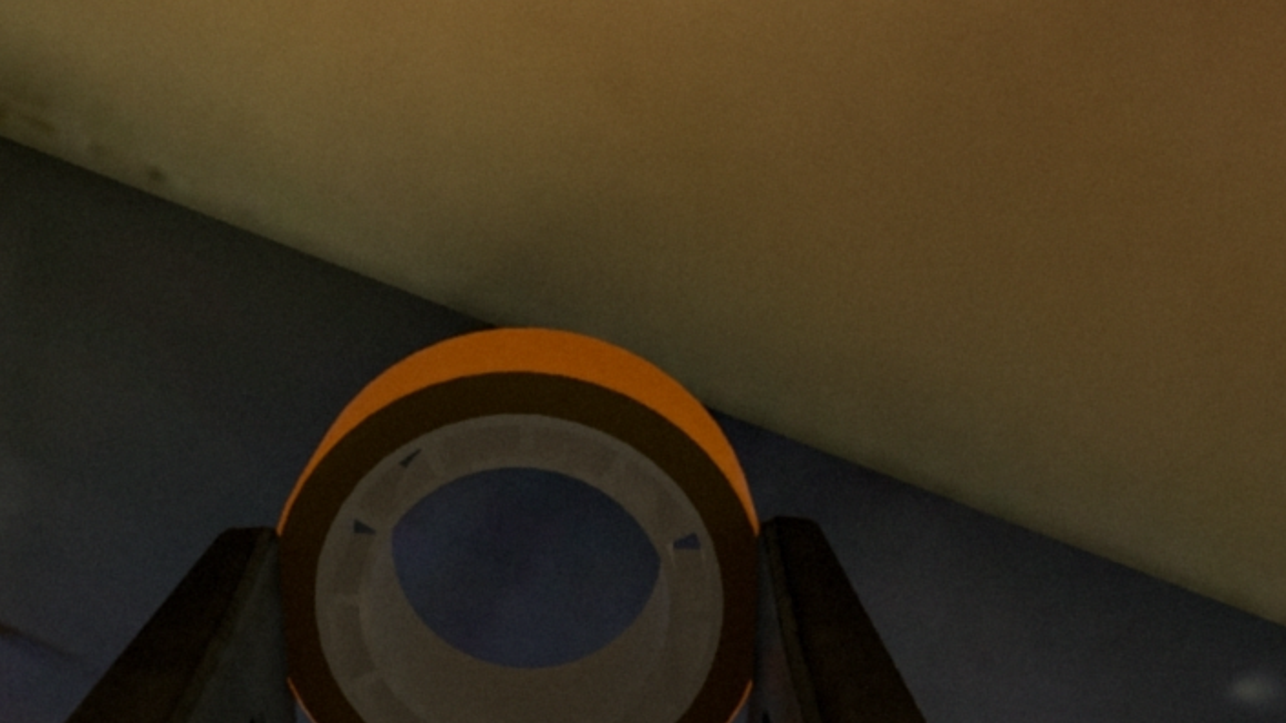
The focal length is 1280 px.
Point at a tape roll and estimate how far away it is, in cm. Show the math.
Location: (655, 720)
Endpoints: (281, 576), (756, 576)
Size in pixels = 756 - 281 = 475 px
Physical size: about 4.0 cm
Depth = focal length * physical size / size in pixels = 1280 * 4.0 / 475 = 10.8 cm
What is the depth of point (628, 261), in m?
0.13
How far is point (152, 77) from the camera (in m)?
0.12
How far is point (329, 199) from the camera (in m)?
0.13
